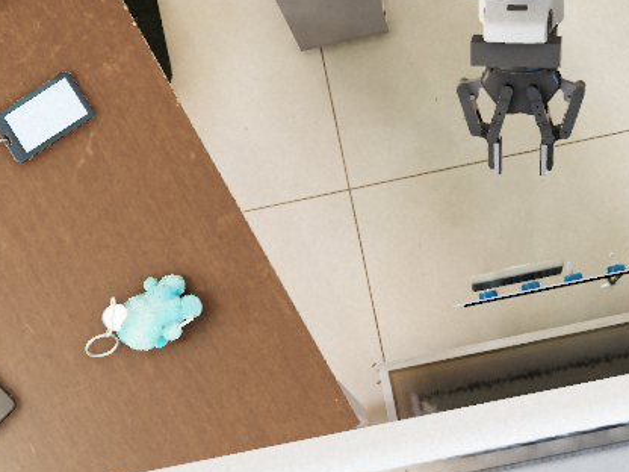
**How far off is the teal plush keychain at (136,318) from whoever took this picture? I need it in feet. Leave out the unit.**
7.9

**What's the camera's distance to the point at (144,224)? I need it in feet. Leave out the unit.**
8.1

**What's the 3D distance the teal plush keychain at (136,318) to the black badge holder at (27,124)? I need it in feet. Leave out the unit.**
0.9

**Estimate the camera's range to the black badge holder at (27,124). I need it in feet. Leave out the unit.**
8.2

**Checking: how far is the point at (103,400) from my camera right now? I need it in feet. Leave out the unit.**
8.1

